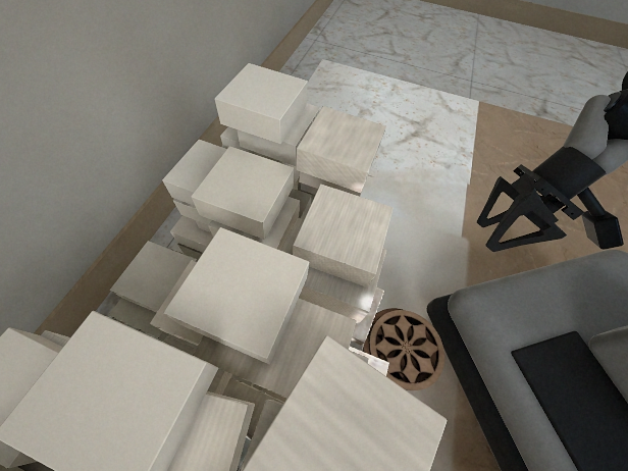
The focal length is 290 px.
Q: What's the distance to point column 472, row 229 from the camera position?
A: 89.8 centimetres
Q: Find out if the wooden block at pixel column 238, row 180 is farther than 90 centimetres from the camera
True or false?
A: False
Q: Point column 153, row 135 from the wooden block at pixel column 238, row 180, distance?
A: 46.2 centimetres
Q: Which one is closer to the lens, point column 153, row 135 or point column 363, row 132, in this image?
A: Point column 363, row 132
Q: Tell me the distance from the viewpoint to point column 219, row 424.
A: 22.5 centimetres
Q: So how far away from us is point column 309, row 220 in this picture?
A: 34.8 centimetres
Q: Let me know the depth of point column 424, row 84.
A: 128.3 centimetres
